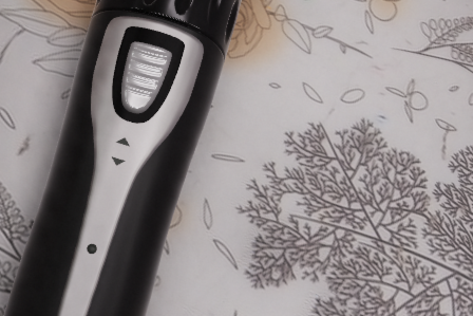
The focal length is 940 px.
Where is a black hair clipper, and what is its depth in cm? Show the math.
Position in the image: (137, 34)
Edges: (64, 115), (192, 157)
Apparent size = √((192 - 64)² + (157 - 115)²) = 135 px
True size ≈ 3.3 cm
Depth = focal length × true size / apparent size = 940 × 3.3 / 135 = 23.0 cm
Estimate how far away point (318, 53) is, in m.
0.28
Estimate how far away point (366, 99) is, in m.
0.28
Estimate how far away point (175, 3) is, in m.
0.23
